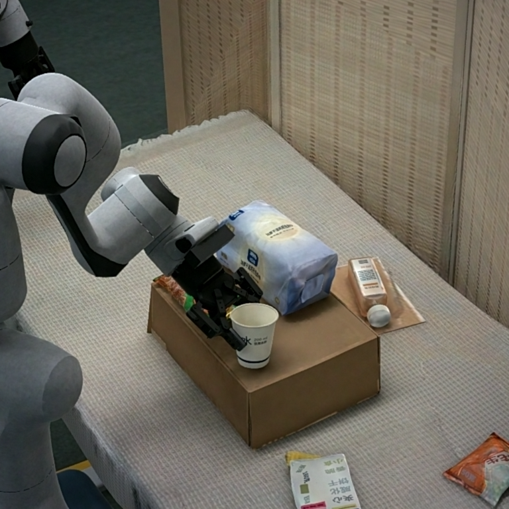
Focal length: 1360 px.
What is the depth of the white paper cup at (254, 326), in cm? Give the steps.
True size ≈ 10.5 cm
Edges: (254, 303), (254, 368)
Size in the image = 368 - 303 = 65 px
Distance from the camera = focal length * true size / size in the image = 1360 * 10.5 / 65 = 219.7 cm
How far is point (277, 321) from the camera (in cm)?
231.2
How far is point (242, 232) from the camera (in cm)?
235.5
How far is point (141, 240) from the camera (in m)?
2.099
